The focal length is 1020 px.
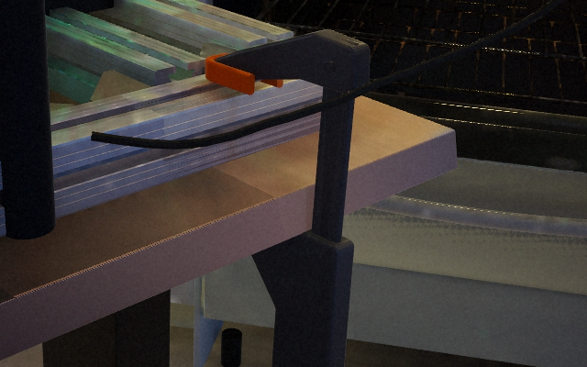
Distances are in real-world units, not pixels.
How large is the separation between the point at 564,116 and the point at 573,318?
465 millimetres

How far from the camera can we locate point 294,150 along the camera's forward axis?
579 mm

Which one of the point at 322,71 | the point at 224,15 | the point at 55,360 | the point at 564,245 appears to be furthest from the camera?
the point at 564,245

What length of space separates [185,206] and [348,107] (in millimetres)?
94

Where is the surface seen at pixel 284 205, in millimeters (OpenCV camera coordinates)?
(-5, 11, 527)

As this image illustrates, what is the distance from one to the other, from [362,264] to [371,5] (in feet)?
1.960

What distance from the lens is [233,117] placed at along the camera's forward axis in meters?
0.549

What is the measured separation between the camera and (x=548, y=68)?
1.790m

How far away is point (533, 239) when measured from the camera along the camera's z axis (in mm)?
1116

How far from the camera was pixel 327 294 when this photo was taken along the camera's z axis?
0.545 meters

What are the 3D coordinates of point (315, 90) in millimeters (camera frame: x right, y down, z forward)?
(13, -54, 592)

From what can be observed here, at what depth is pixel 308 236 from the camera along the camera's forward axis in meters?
0.544

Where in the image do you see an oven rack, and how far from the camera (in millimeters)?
(397, 38), 1187 millimeters

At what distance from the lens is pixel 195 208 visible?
504 mm

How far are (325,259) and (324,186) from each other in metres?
0.039

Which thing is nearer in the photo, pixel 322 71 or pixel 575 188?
pixel 322 71

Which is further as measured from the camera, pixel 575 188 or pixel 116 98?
pixel 575 188

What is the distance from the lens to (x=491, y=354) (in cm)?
139.9
